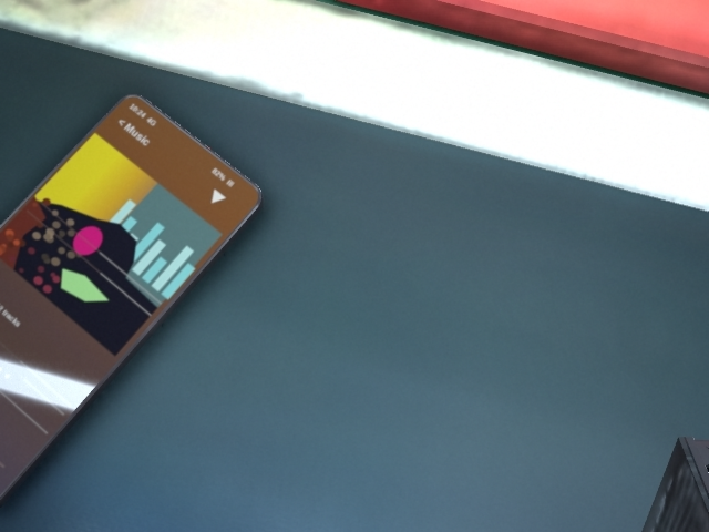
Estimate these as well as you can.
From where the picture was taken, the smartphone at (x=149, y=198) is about 0.315 metres away.
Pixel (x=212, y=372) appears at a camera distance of 0.307 metres.
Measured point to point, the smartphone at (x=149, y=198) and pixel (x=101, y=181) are 0.021 metres apart.
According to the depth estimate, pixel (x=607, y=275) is 0.317 metres from the camera.
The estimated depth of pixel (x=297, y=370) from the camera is 0.307 metres.
